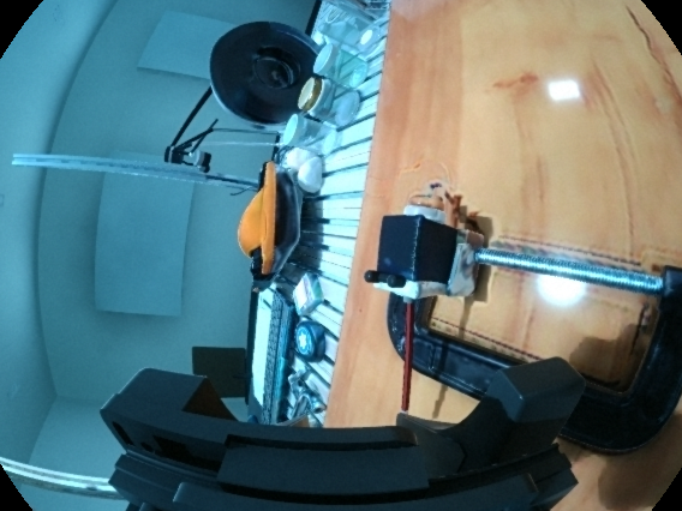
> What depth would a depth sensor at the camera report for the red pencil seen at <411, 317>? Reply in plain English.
Looks like 204 mm.
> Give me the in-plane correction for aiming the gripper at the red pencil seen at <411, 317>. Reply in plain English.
Approximately 46 mm to the right and 28 mm up.
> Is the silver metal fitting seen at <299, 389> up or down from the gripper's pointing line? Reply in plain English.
For pointing at the silver metal fitting seen at <299, 389>, the required vertical shift in the gripper's own frame is down.
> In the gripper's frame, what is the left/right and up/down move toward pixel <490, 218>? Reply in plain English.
Move 127 mm to the right and 101 mm up to align with pixel <490, 218>.
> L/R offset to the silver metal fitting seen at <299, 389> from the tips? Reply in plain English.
Looks like 90 mm to the left.
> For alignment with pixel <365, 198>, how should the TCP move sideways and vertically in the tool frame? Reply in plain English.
The move is 24 mm to the right and 103 mm up.
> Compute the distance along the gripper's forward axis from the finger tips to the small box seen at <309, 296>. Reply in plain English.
Around 313 mm to go.
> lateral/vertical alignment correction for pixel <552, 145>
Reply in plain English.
Just 170 mm to the right and 173 mm up.
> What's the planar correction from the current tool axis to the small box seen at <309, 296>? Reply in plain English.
In the gripper's frame, pointing the fingers straight at the small box seen at <309, 296> calls for a shift of 66 mm to the left and 63 mm down.
